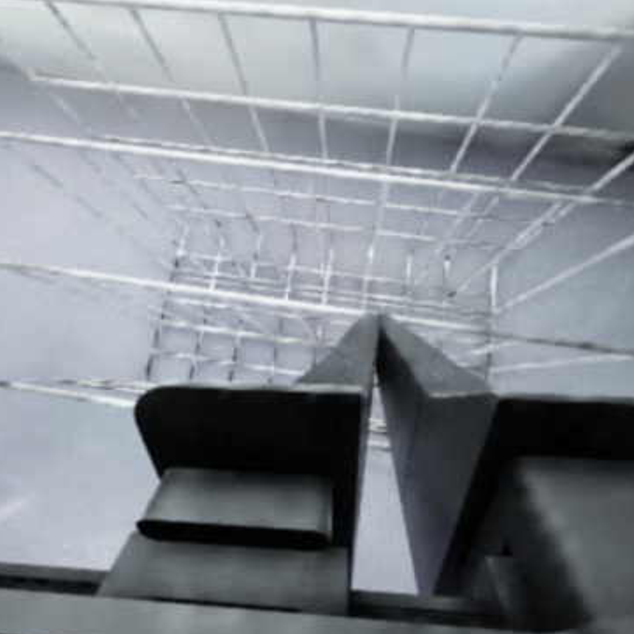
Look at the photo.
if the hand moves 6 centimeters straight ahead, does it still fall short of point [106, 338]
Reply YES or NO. YES.
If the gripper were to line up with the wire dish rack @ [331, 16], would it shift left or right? Left.
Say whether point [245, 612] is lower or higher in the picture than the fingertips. Lower.
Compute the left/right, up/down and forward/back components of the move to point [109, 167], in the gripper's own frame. 21 centimeters left, 4 centimeters up and 18 centimeters forward.
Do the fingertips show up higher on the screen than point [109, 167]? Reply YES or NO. NO.
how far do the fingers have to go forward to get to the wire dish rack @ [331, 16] 2 centimeters.
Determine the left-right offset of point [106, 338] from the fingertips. 19 centimeters left.
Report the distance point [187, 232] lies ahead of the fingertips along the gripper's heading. 14 centimeters.
